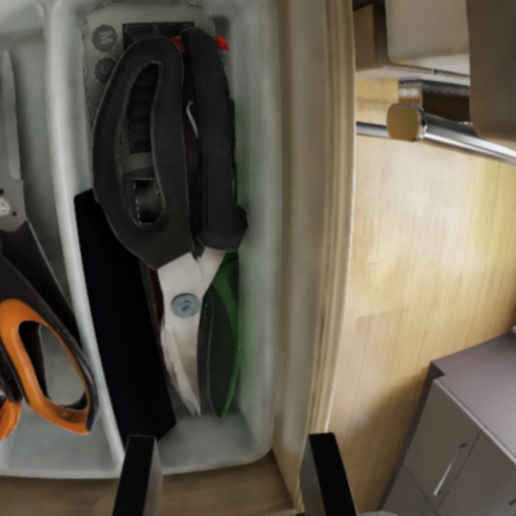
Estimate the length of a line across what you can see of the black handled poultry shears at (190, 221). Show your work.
True size ≈ 6.6 cm
Edges: (113, 230), (245, 216)
Size in the image = √((245 − 113)² + (230 − 216)²) = 133 px
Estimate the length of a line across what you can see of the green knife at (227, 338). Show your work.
True size ≈ 1.9 cm
Edges: (209, 338), (239, 338)
Size in the image = 239 − 209 = 30 px
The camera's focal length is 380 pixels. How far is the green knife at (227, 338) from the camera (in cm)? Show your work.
Depth = focal length × true size ÷ size in the image = 380 × 1.9 ÷ 30 = 24.1 cm
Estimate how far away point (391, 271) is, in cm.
115.4
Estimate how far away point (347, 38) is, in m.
0.118
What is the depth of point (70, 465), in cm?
20.5
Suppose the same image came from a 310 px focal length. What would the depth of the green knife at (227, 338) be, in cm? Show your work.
Depth = focal length × true size ÷ size in the image = 310 × 1.9 ÷ 30 = 19.6 cm
